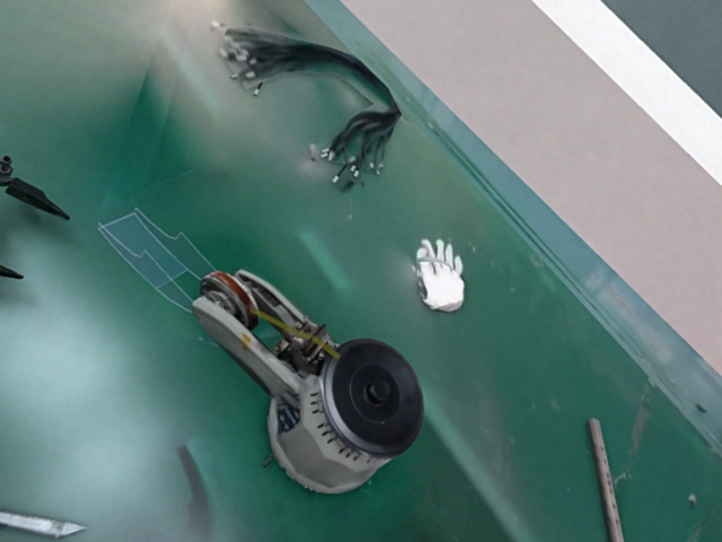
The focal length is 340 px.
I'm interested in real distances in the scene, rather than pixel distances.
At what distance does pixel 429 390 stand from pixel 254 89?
0.732m

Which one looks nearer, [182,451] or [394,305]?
[182,451]

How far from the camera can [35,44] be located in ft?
1.884

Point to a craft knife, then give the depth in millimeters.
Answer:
[41, 529], 295 millimeters

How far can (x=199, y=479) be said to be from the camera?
36.3cm

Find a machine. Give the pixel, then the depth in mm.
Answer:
(350, 429), 319 mm

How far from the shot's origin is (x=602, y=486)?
0.585 m

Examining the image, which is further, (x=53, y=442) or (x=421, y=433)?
(x=421, y=433)

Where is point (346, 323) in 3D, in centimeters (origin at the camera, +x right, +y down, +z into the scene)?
(-2.3, 8.4, 54.7)

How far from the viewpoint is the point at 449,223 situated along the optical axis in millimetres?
824

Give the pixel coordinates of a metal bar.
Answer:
[600,455]

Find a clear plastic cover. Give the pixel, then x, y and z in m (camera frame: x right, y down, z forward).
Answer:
[144,243], at (-0.299, -0.038, 0.471)

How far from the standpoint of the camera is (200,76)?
2.345 ft

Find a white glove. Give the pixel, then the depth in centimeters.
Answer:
[438, 296], 63.9 centimeters

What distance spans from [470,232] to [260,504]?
70.2 centimetres

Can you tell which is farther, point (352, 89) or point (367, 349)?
point (352, 89)

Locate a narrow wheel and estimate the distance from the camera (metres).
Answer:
(211, 285), 0.381 metres

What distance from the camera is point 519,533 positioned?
1.590ft

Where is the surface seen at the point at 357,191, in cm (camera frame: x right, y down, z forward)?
(-0.9, -17.2, 73.6)

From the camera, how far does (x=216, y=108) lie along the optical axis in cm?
68.2

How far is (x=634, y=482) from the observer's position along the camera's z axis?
63.3 cm

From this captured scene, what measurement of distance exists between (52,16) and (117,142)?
1.080 ft

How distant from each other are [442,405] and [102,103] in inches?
29.55
